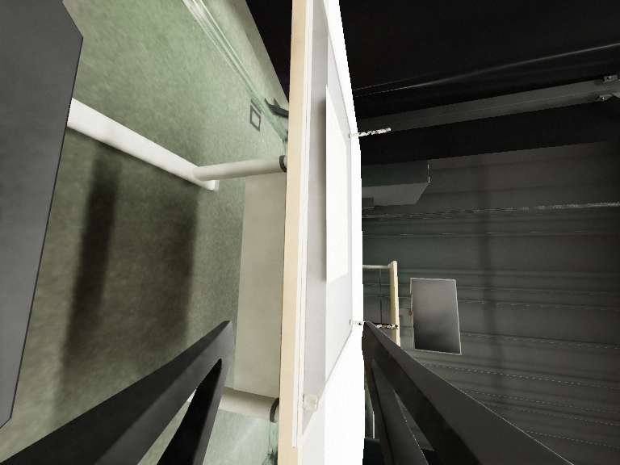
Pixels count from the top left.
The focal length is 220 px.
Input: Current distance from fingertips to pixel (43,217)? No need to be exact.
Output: 37 cm
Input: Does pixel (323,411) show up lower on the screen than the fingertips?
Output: yes
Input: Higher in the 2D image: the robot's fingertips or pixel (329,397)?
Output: the robot's fingertips
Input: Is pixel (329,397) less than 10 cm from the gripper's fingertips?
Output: no
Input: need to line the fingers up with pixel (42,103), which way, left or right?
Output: left
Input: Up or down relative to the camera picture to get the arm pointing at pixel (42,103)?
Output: up
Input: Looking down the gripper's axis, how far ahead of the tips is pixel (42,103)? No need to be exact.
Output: 24 cm
